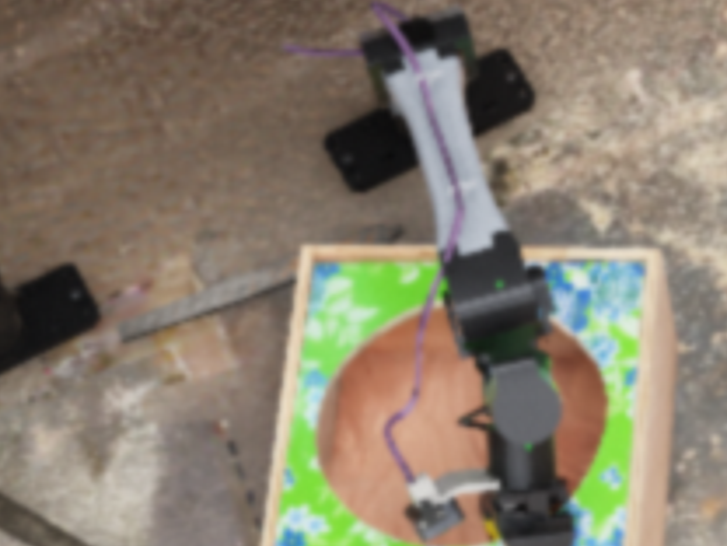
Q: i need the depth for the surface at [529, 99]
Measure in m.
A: 3.55 metres
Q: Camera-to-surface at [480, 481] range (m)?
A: 3.07 metres
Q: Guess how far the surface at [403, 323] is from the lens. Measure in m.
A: 3.40 metres
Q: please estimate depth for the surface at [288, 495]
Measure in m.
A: 3.18 metres
